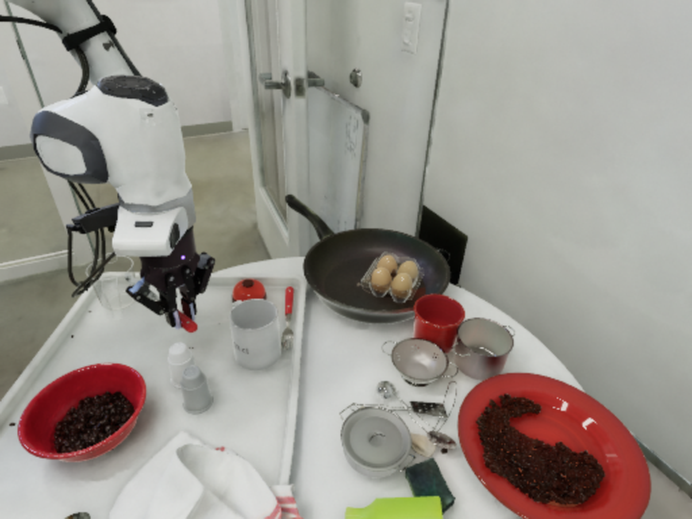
The depth of the red plate seen at 561,422 is 0.70 meters.
The distance of the red plate seen at 561,422 from the spot at pixel 460,504 is about 0.23 meters.
Of the pair the spot at pixel 469,225 and the spot at pixel 542,416, the one farther out is the spot at pixel 469,225.
The image puts the spot at pixel 460,504 at a depth of 0.59 meters.
From the lens, the spot at pixel 429,127 is about 1.21 meters away.
The spot at pixel 471,220 sits 1.14 meters from the camera.
